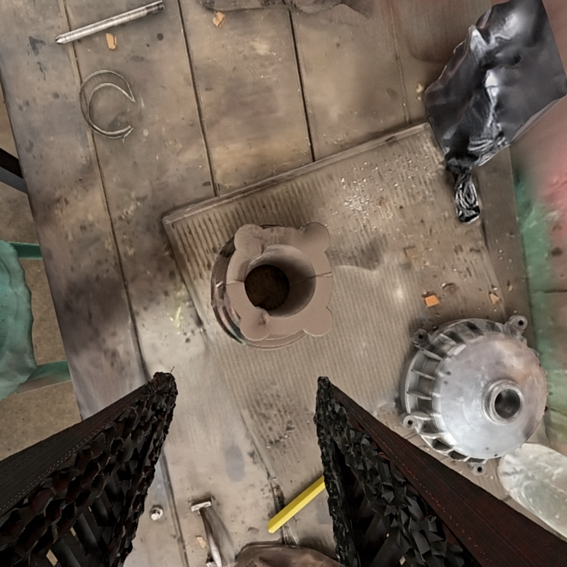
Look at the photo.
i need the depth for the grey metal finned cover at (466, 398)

0.287 meters

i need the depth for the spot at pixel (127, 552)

0.053 meters

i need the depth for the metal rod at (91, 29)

0.289 meters

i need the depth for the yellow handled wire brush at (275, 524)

0.264 meters

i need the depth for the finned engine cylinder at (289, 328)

0.191 meters

